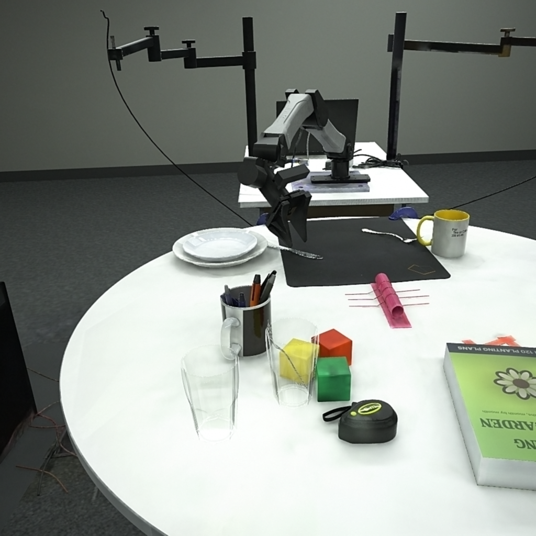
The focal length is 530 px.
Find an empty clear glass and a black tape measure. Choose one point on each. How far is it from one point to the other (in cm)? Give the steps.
Empty clear glass: pixel (210, 379), depth ≈ 68.1 cm
Black tape measure: pixel (369, 413), depth ≈ 73.1 cm
Difference across the image ≈ 22.0 cm
Depth difference = 73.1 − 68.1 = 5.0 cm
Distance = √(difference across the image² + depth difference²) = √(22.0² + 5.0²) = 22.6 cm
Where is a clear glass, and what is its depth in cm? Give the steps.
Pixel: (294, 356)
Edge pixels: (292, 317), (292, 409)
Apparent size = 409 − 317 = 92 px
True size ≈ 13.6 cm
Depth = focal length × true size / apparent size = 530 × 13.6 / 92 = 78.3 cm
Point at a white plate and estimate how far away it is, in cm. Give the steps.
Pixel: (209, 243)
Edge pixels: (182, 246), (255, 246)
Apparent size = 255 − 182 = 73 px
True size ≈ 18.6 cm
Depth = focal length × true size / apparent size = 530 × 18.6 / 73 = 135.0 cm
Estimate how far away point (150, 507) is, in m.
0.65
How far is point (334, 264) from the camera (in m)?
1.28
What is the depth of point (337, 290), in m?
1.15
